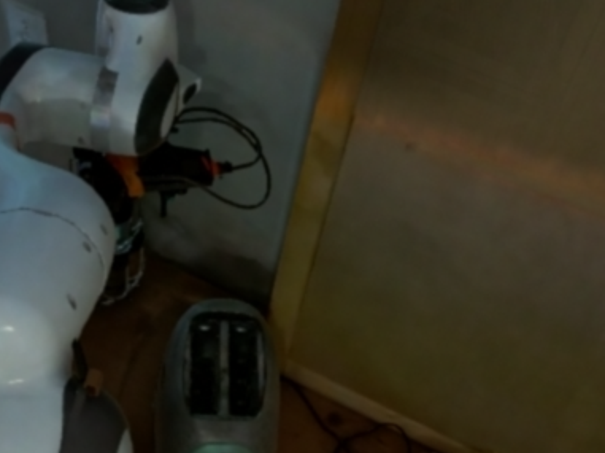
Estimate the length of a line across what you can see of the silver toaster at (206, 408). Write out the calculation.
Real span ~ 17.9 cm
Endpoints: (152, 408), (279, 408)
Apparent span = 279 - 152 = 127 px
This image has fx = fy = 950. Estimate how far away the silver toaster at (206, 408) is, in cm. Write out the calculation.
Distance from the camera = focal length * real span / apparent span = 950 * 17.9 / 127 = 133.9 cm
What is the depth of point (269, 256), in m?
1.48
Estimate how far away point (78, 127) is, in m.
0.95
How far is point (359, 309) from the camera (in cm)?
129.3
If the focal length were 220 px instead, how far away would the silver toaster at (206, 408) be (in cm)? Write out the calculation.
Distance from the camera = focal length * real span / apparent span = 220 * 17.9 / 127 = 31.0 cm
